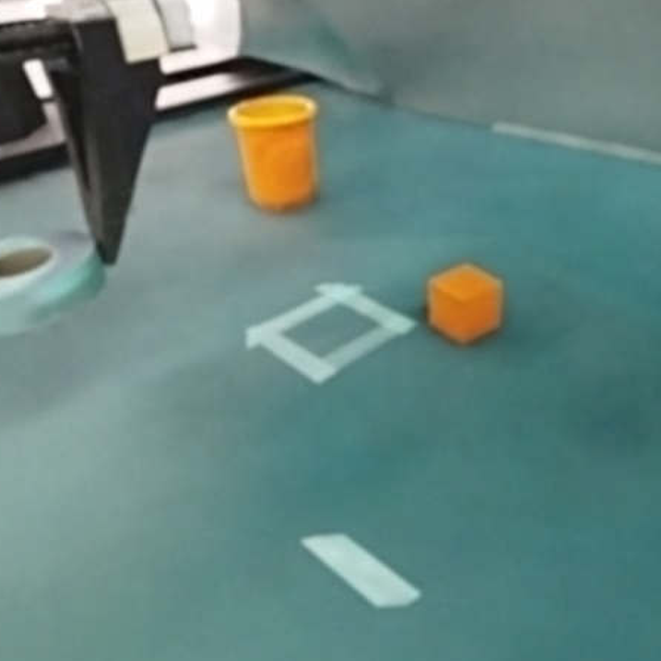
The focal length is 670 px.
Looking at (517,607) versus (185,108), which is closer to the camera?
(517,607)

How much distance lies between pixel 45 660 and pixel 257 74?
2.636 feet

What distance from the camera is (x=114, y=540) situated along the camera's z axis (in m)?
0.24

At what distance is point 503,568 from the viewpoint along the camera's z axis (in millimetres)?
213

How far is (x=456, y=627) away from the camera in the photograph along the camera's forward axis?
19.8cm

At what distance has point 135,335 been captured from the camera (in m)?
0.35

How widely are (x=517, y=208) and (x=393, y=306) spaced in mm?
150

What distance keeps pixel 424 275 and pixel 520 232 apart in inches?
3.22

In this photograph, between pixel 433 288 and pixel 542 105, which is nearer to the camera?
pixel 433 288

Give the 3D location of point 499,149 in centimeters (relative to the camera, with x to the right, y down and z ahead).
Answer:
(14.6, -15.5, 55.1)

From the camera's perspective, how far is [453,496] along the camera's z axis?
0.24m

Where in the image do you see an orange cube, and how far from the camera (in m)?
[461,304], 0.307 m

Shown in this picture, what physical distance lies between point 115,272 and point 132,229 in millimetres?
65

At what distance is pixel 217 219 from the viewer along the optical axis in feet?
1.56

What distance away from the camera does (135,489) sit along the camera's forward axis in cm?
26.1

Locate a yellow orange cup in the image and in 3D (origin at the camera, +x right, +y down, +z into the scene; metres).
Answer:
(291,167), at (-0.025, -0.114, 0.460)

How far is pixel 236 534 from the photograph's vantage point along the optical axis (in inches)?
9.33

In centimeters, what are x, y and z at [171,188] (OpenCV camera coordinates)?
(-12.3, -11.5, 53.7)
